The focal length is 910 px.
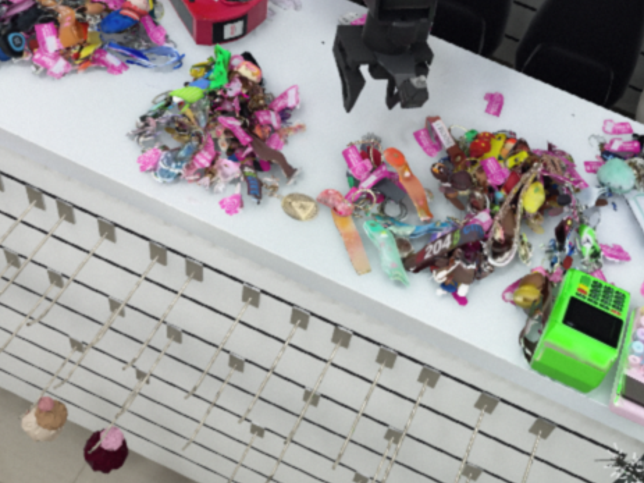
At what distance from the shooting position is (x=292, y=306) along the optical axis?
1.22 meters

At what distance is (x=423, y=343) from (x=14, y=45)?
2.165 feet

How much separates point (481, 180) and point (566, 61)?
1301mm

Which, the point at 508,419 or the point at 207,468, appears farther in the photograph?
the point at 207,468

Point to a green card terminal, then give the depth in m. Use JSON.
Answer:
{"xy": [598, 312], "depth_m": 1.059}

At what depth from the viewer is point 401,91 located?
1.00 m

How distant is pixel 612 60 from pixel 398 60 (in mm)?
1456

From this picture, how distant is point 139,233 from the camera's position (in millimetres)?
1253

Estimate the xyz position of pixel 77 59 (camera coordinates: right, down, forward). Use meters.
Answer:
(-0.324, -0.241, 1.228)

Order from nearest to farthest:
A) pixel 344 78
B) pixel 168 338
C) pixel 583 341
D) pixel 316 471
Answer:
pixel 583 341
pixel 344 78
pixel 168 338
pixel 316 471

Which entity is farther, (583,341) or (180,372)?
(180,372)

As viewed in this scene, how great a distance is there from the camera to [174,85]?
122.1cm

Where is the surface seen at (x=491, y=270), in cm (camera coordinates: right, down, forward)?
(20.9, 3.6, 111.5)

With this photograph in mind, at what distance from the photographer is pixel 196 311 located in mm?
1354

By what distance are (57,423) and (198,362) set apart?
0.31 metres

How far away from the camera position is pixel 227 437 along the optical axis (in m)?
1.68

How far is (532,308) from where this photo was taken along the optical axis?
1.07 metres

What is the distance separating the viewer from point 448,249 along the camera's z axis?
109.2cm
